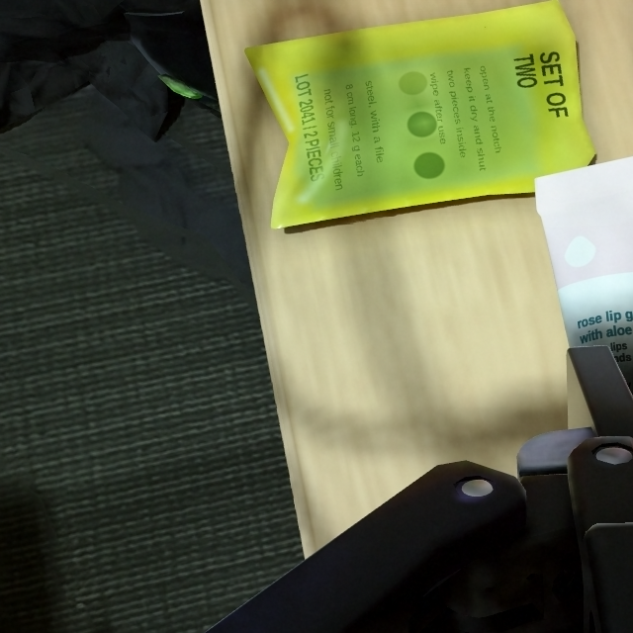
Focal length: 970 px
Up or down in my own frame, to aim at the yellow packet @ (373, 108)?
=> up
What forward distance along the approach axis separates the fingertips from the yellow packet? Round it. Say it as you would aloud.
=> fourteen centimetres
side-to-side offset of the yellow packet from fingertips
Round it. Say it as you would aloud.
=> left five centimetres
